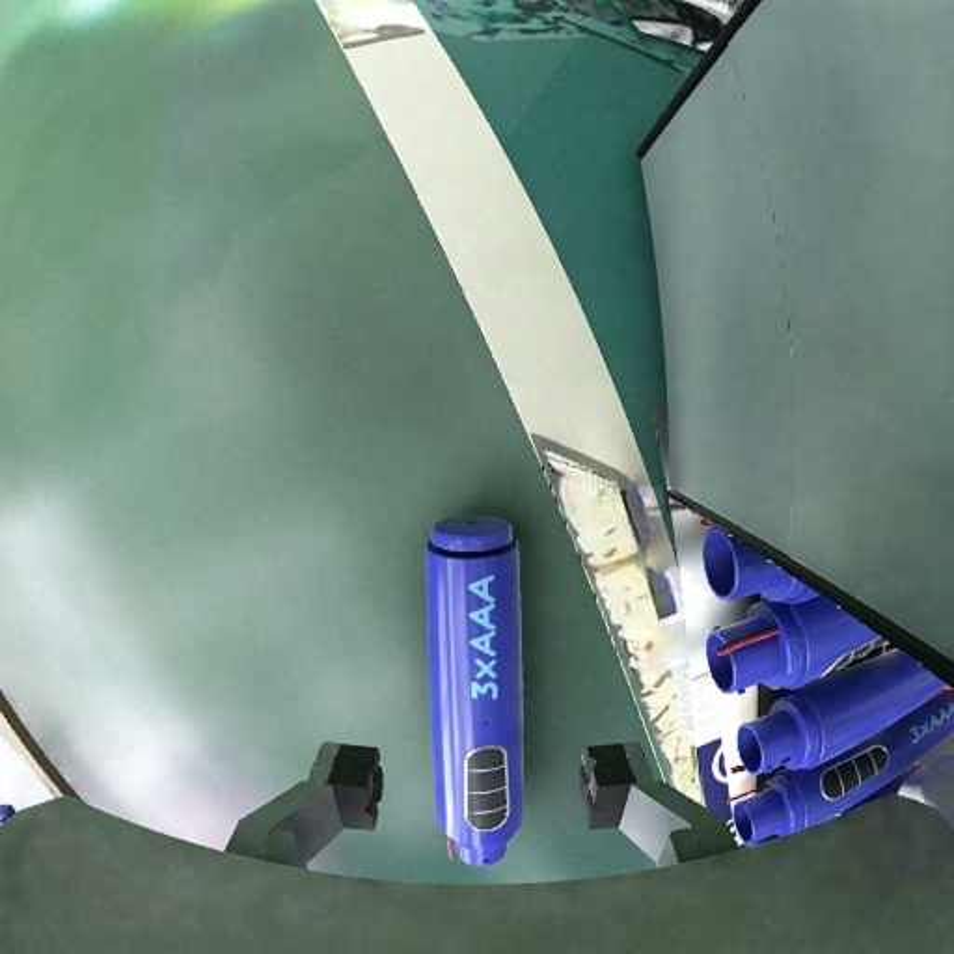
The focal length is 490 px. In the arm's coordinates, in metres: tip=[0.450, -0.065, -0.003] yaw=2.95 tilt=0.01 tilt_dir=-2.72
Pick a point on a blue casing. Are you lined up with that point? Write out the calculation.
Blue casing: at (485, 804)
Where the gripper would land: (479, 673)
Offset right in the image ≈ 0.003 m
Offset up in the image ≈ -0.066 m
Image right, in the arm's axes = (cos(yaw), sin(yaw)) = (cos(2.95), sin(2.95)) = (-0.982, 0.190)
Image up, in the arm's axes = (-sin(yaw), cos(yaw)) = (-0.190, -0.982)
Move = offset right × image right + offset up × image up = 0.003 × (-0.982, 0.190) + (-0.066) × (-0.190, -0.982) = (0.010, 0.065) m
Target = tip + move = (0.450, -0.065) + (0.010, 0.065) = (0.460, 0.000) m
Distance to move = √(0.010² + 0.065²) = 0.066 m
Lined up (within 0.02 m)? 0.066 ≥ 0.02, so no
